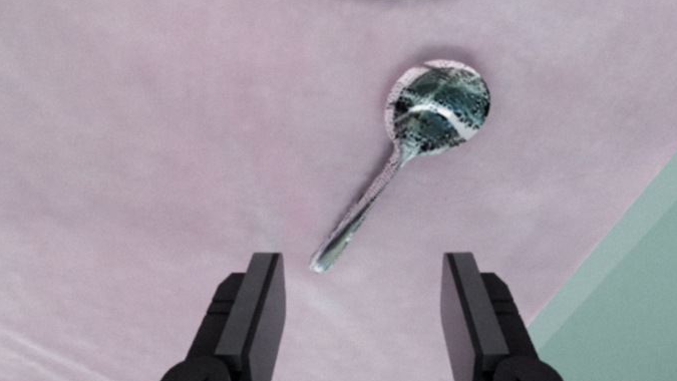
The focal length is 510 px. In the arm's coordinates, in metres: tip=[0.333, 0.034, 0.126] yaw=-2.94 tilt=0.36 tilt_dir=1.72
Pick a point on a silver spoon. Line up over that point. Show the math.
Silver spoon: at (424, 123)
Going straight down, the gripper lands at: (368, 70)
Offset right in the image ≈ 0.023 m
Offset up in the image ≈ -0.025 m
Image right, in the arm's axes = (cos(yaw), sin(yaw)) = (cos(-2.94), sin(-2.94)) = (-0.980, -0.200)
Image up, in the arm's axes = (-sin(yaw), cos(yaw)) = (0.200, -0.980)
Move = offset right × image right + offset up × image up = 0.023 × (-0.980, -0.200) + (-0.025) × (0.200, -0.980) = (-0.028, 0.020) m
New position = tip + move = (0.333, 0.034) + (-0.028, 0.020) = (0.305, 0.054) m
Length of the move = √((-0.028)² + 0.020²) = 0.034 m
Lined up already (within 0.02 m)? 0.034 ≥ 0.02, so no
